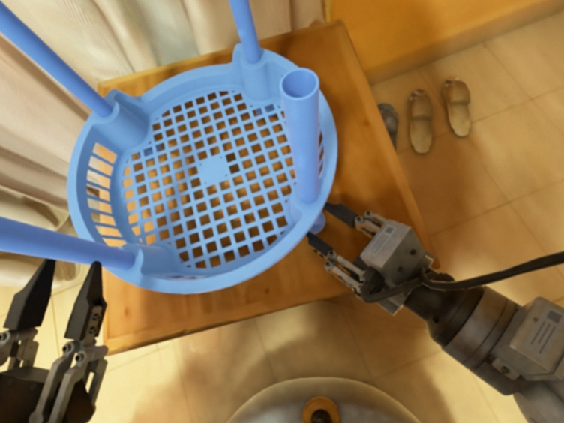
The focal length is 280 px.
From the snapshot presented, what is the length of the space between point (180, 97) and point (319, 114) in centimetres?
23.9

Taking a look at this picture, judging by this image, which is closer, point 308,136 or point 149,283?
point 308,136

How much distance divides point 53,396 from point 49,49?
1.047 feet

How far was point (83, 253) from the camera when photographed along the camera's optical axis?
23.8 centimetres

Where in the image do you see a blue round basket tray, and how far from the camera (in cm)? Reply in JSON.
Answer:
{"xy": [121, 133], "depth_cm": 39.0}

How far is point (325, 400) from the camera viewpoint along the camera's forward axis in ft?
1.73

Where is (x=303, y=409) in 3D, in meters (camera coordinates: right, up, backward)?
(0.041, -0.384, -0.537)

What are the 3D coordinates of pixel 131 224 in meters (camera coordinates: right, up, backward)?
(-0.206, -0.018, -0.382)

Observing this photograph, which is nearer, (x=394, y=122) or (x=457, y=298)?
(x=457, y=298)

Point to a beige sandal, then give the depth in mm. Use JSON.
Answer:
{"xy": [451, 88], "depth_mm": 952}

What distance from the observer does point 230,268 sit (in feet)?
1.14

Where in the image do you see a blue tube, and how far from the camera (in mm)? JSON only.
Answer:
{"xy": [302, 88], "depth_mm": 163}

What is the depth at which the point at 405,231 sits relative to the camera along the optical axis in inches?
9.45

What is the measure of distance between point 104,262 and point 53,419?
120 mm

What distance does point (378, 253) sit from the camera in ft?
0.80

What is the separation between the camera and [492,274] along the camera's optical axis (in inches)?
7.77

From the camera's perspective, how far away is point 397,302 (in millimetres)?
273

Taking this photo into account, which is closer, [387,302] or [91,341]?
[91,341]

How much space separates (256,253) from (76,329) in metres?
0.19

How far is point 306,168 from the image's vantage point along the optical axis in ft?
0.72
